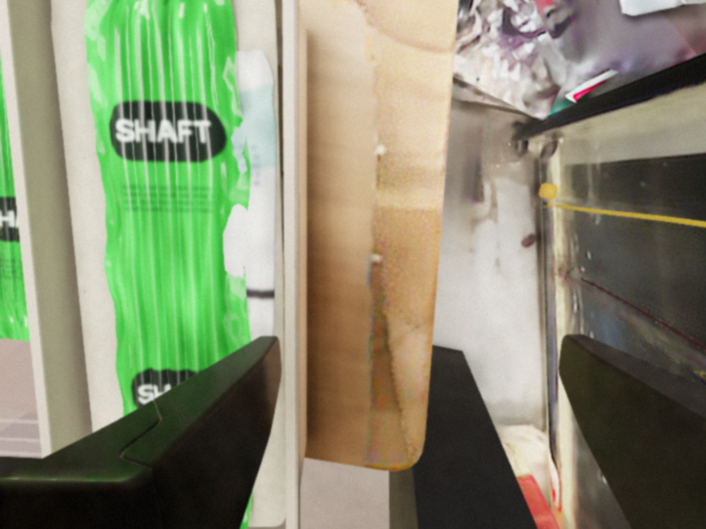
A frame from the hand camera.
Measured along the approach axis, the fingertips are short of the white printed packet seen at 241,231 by 3.9 inches.
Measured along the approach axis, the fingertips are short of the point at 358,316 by 6.5 inches.
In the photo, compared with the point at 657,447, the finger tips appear higher.
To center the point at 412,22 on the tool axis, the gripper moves 0.4 inches to the right and 3.8 inches up.
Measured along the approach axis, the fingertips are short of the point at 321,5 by 7.5 inches.
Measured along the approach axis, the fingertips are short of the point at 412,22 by 7.4 inches.
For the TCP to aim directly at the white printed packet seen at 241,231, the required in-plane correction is 2.7 inches to the left and 0.1 inches up.
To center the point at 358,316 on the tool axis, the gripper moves 0.8 inches to the left and 2.8 inches down.
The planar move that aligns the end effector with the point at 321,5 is 1.6 inches to the left and 4.1 inches up.
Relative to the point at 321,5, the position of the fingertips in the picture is lower.
